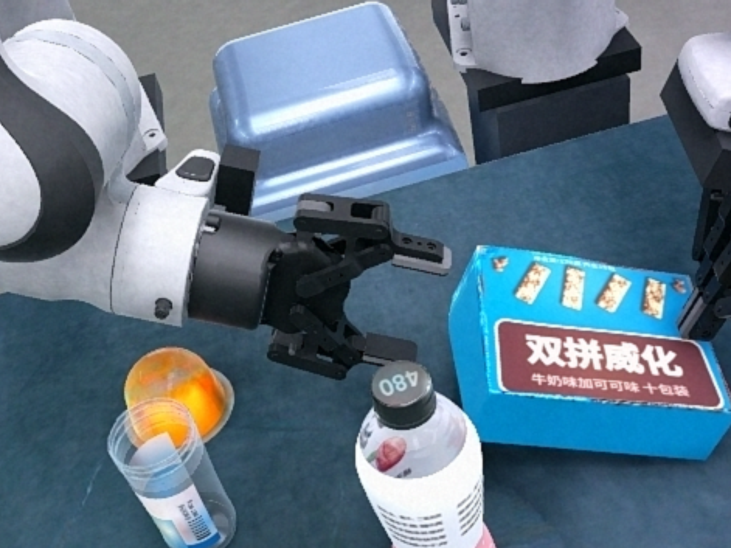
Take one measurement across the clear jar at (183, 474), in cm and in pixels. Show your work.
Actual span: about 5.1 cm
Edges: (138, 497), (210, 461)
Span in the image = sqrt((210 - 138)^2 + (497 - 461)^2) = 80 px
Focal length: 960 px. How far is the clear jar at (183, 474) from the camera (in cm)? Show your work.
Depth = focal length * actual span / span in the image = 960 * 5.1 / 80 = 61.2 cm
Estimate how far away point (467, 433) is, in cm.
49.1
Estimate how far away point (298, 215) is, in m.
0.595
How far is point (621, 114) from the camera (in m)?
1.002
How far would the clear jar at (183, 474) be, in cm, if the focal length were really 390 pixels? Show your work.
Depth = focal length * actual span / span in the image = 390 * 5.1 / 80 = 24.9 cm
